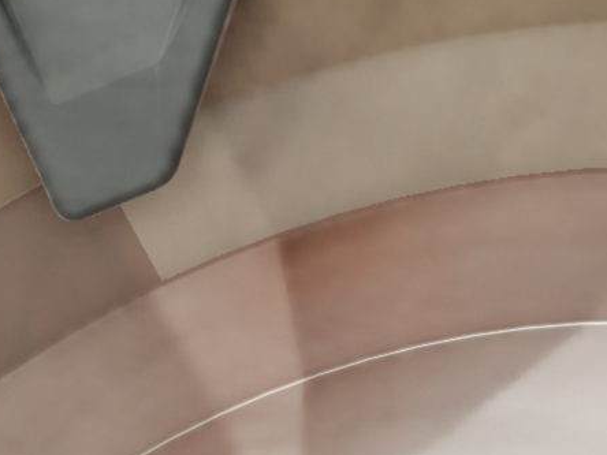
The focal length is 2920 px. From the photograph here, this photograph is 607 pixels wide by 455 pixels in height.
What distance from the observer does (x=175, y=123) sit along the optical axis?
285 mm

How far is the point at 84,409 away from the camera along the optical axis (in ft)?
1.06

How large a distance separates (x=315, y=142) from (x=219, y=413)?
0.103ft

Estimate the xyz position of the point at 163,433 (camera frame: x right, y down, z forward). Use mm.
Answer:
(-15, 22, 320)

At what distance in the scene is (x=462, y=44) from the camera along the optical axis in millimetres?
308

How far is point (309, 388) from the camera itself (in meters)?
0.32

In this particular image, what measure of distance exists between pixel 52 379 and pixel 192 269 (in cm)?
2.0

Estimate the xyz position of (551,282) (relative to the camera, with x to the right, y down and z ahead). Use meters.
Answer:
(0.026, 0.006, 0.309)

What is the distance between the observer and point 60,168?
28.7 cm

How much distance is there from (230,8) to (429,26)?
0.03 metres

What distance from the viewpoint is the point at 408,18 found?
30.7 centimetres

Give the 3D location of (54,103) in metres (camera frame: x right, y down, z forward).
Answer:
(-0.024, -0.012, 0.285)

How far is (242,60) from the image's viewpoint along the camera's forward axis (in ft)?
1.02

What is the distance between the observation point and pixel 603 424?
30.0 cm

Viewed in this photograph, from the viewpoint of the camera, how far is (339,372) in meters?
0.32
